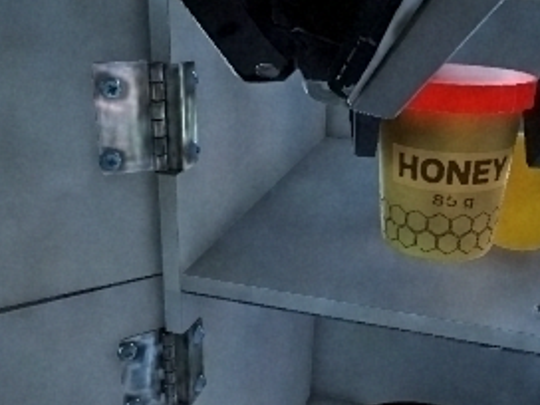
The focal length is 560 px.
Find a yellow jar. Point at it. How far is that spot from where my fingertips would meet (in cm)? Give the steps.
Where the fingertips would meet: at (446, 135), depth ~ 17.2 cm
Yellow jar: at (435, 163), depth ~ 15.9 cm
Forward = object depth - fingertip depth = 15.9 - 17.2 = -1.3 cm
Right of the fingertips ~ -0.5 cm
Down from the fingertips ~ 1.0 cm
Straight-line distance = sqrt(forward**2 + right**2 + down**2) = sqrt((-1.3)**2 + (-0.5)**2 + 1.0**2) = 1.7 cm
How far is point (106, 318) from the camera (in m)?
0.258
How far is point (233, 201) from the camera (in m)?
0.312
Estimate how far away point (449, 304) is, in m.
0.251
